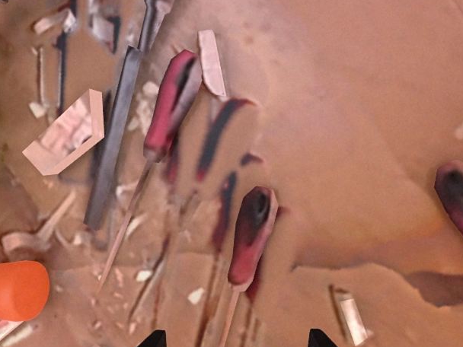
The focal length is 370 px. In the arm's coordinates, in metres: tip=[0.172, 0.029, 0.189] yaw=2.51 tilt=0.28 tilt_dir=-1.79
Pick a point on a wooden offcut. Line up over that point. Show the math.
Wooden offcut: at (49, 157)
Going straight down, the gripper lands at: (260, 254)
Offset right in the image ~ -0.118 m
Offset up in the image ~ 0.049 m
Image right, in the arm's axes = (cos(yaw), sin(yaw)) = (cos(2.51), sin(2.51)) = (-0.807, 0.590)
Image up, in the arm's axes = (-sin(yaw), cos(yaw)) = (-0.590, -0.807)
Move = offset right * image right + offset up * image up = -0.118 * (-0.807, 0.590) + 0.049 * (-0.590, -0.807) = (0.066, -0.109) m
New position = tip + move = (0.172, 0.029) + (0.066, -0.109) = (0.238, -0.080) m
Length of the move = sqrt(0.066**2 + (-0.109)**2) = 0.127 m
Already lined up (within 0.02 m)? 0.127 >= 0.02, so no
